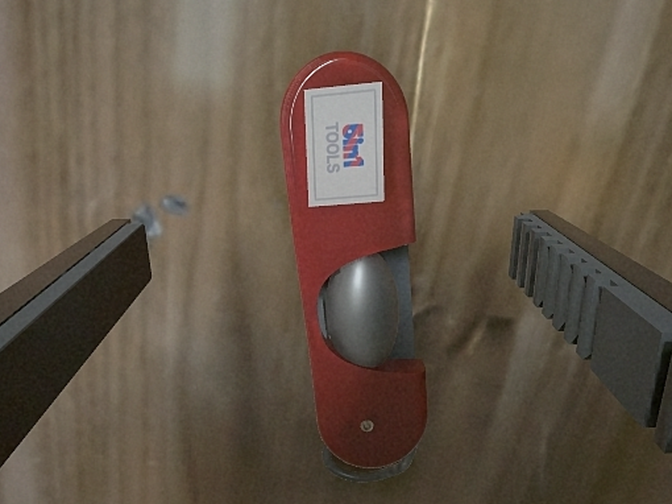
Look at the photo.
<question>Find the distance between pixel [137, 388] and the camera.
[A] 18 centimetres [B] 11 centimetres</question>
<answer>A</answer>
<question>Depth to pixel [232, 441], please.
[A] 19 centimetres [B] 41 centimetres</question>
<answer>A</answer>
<question>Let me know the depth of the red swiss knife at [344, 285].
[A] 7 centimetres [B] 13 centimetres</question>
<answer>B</answer>
<question>camera to pixel [53, 69] distance pls
[A] 7 centimetres [B] 14 centimetres</question>
<answer>B</answer>
<question>Pixel [293, 115] is it farther from camera than pixel [581, 147]?
[A] No [B] Yes</question>
<answer>A</answer>
